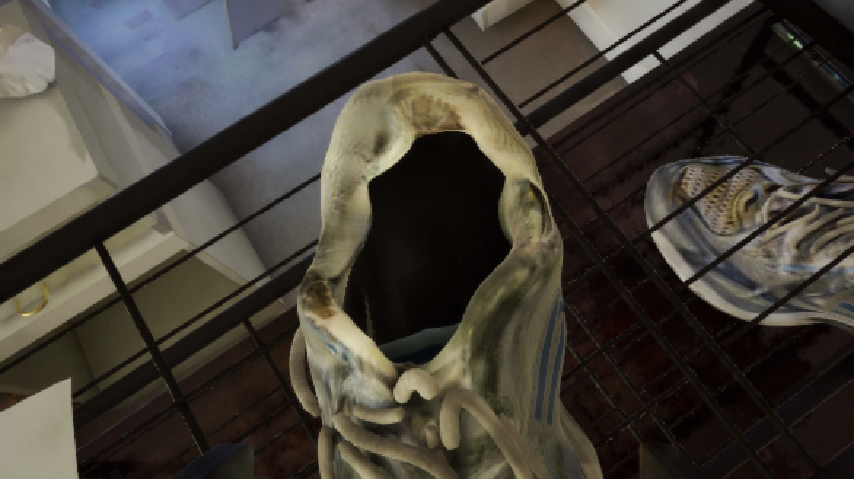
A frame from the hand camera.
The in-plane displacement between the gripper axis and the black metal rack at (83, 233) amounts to 7.1 in left and 2.6 in up.
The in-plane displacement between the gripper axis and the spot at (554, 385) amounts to 1.4 in right and 0.4 in up.
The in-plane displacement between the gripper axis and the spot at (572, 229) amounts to 2.1 in right and 2.7 in up.
